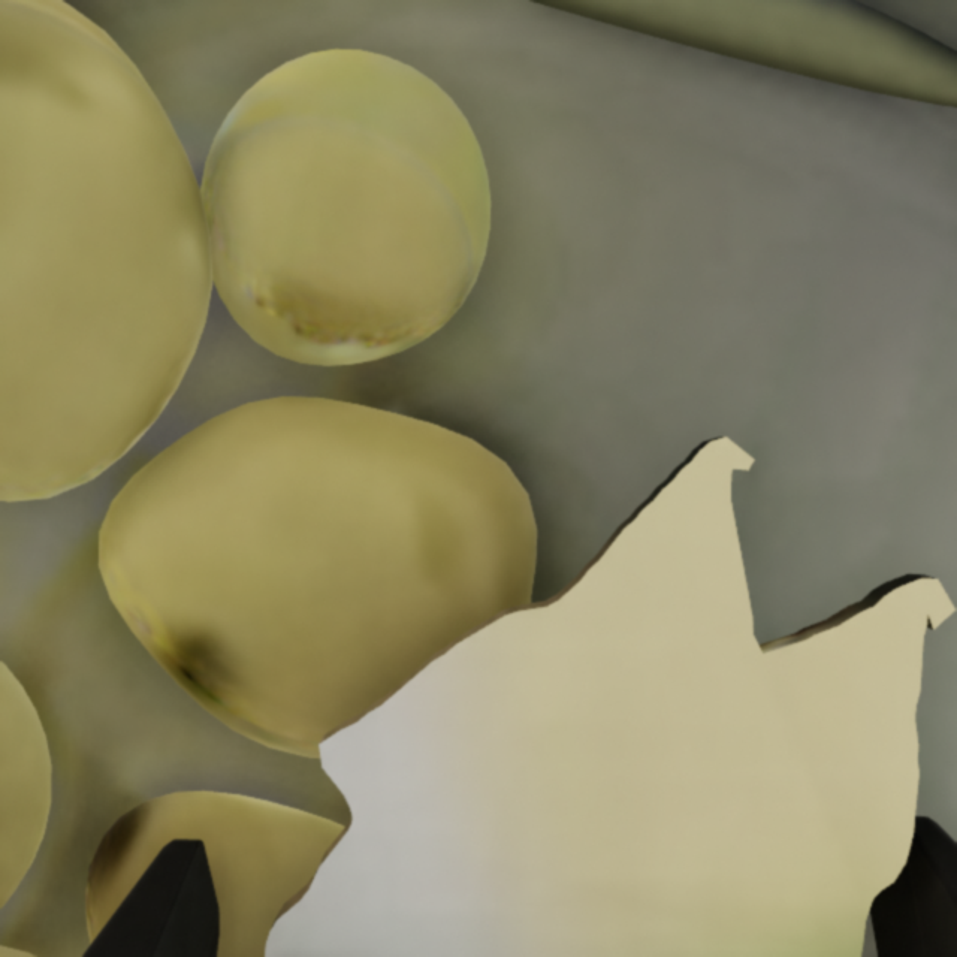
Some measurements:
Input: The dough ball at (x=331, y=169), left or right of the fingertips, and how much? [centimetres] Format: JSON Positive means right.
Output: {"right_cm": -2.2}
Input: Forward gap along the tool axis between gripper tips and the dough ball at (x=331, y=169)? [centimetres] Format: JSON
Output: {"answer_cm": 4.6}
